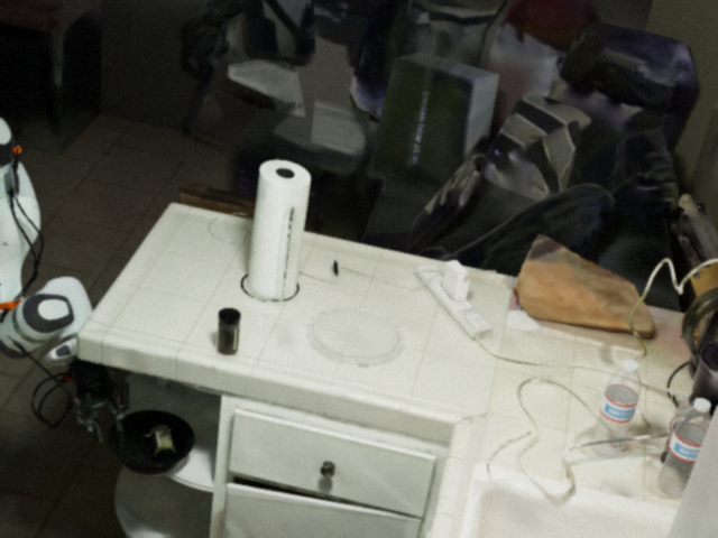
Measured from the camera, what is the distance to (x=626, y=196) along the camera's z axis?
3.516 m

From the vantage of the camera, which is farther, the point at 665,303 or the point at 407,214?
the point at 407,214

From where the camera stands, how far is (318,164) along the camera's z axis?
429.6cm

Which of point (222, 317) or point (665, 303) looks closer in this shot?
point (222, 317)

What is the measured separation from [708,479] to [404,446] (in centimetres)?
165.3

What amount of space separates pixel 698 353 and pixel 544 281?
358mm

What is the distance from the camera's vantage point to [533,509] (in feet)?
7.390

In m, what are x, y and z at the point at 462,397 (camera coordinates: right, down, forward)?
(0.204, 0.252, 2.444)

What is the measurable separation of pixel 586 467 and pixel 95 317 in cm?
100.8

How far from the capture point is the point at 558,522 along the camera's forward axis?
2.255m

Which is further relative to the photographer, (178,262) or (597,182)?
(597,182)

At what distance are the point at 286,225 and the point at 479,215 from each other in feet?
5.402

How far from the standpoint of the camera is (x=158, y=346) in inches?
96.32

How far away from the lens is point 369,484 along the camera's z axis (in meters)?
2.486

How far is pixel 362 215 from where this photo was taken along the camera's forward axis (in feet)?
14.544

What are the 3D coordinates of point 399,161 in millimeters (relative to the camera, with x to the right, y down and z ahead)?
(138, -360, 4184)

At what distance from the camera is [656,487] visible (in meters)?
2.292

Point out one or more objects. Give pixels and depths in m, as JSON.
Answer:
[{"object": "drawer", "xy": [254, 447], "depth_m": 2.497}, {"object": "clear water bottle", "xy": [618, 387], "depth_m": 2.262}, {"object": "white power strip", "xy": [460, 316], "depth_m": 2.640}, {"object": "brown wedge", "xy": [571, 297], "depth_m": 2.685}, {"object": "white paper towel roll", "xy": [270, 214], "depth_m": 2.529}, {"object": "clear round disc", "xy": [355, 328], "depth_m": 2.570}]
